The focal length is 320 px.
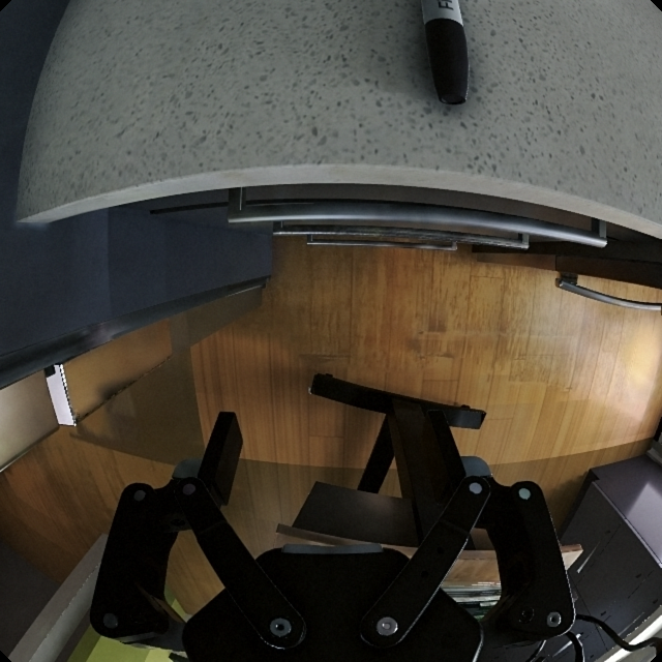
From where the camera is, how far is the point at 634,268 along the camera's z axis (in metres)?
0.30

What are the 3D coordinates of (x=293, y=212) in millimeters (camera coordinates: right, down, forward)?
(-27, -86, 219)

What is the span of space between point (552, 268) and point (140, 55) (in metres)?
0.70

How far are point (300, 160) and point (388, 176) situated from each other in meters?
0.05

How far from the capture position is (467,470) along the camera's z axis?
105 mm

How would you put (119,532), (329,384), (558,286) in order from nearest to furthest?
(119,532)
(558,286)
(329,384)

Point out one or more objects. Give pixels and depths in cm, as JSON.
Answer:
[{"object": "marker", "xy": [443, 22], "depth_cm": 9.9}]

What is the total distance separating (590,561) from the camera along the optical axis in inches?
34.31

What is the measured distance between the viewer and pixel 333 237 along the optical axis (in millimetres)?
1015

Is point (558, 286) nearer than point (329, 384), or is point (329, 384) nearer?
point (558, 286)

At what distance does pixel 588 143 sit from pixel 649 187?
0.213 feet

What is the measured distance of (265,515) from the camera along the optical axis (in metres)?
1.32

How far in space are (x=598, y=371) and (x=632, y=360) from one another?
0.837 ft

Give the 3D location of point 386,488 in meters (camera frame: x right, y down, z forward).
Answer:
(0.238, 0.679, 1.235)

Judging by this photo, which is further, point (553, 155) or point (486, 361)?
point (486, 361)

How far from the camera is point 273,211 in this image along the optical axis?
219 millimetres

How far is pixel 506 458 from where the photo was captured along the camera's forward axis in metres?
1.17

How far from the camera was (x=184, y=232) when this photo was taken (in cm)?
46.5
